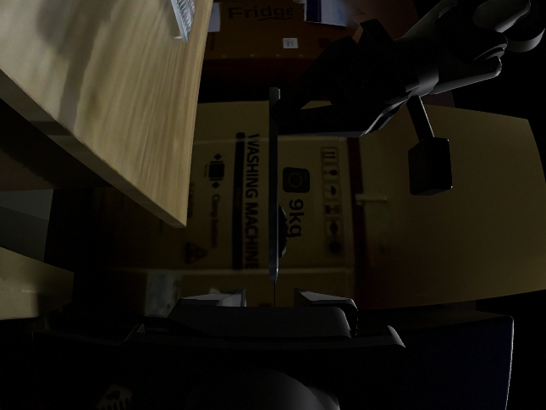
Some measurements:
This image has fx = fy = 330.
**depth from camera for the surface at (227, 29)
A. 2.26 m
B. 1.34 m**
B

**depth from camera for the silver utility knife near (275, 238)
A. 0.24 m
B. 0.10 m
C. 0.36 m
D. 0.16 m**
A

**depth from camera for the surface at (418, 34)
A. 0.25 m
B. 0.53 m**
A

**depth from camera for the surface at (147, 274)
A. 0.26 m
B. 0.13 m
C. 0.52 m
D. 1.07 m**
D

